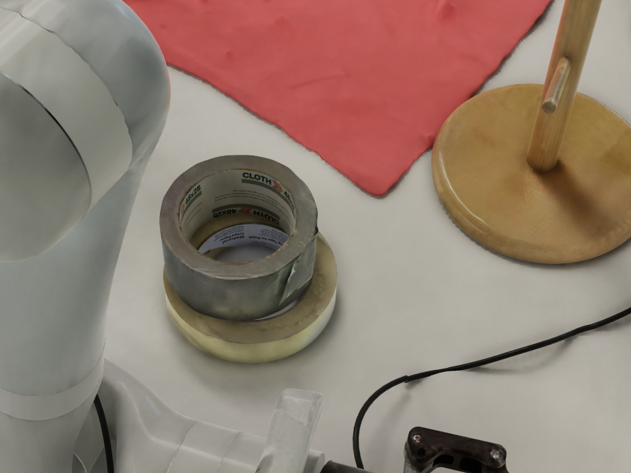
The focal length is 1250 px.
The distance between the lens and the grey tape roll at 215,186 is 84.3 cm.
The distance between the lens and the spot at 90,77 is 46.7 cm.
The distance between the lens and the wooden mug tree at 533,138 is 90.1 cm.
The distance between the lens and the thin black cable at 595,325 is 85.2 cm.
The distance between the lens and the spot at 342,396 is 81.9 cm.
The distance between the lens and the beige tape roll at 320,306 is 83.1 cm.
Relative to the spot at 44,371, the spot at 265,402 is further back by 19.0 cm.
